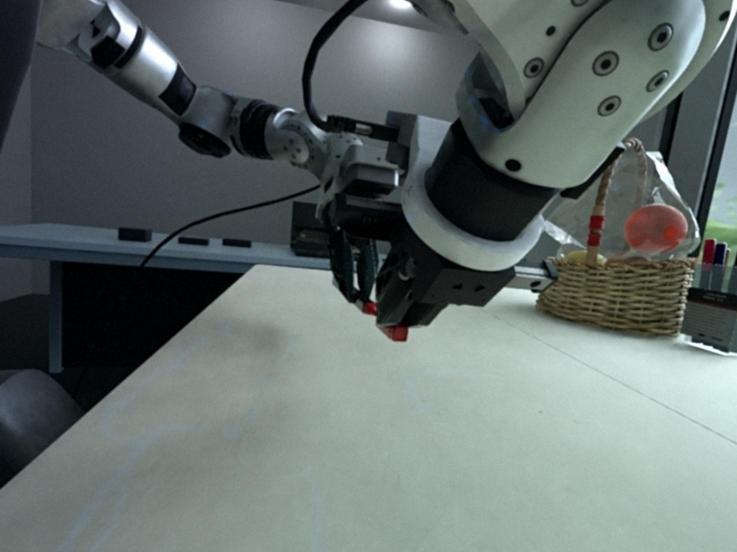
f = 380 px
1. How far does the camera sit from the wicker basket at [627, 309]?
Its depth is about 56.2 cm.
2. What distance separates the wicker basket at [627, 309] from the point at [628, 3]?
About 58.4 cm, straight-line.
3. Answer this for the image: the point at [56, 11] closer to the camera than the point at [388, 156]?
Nope
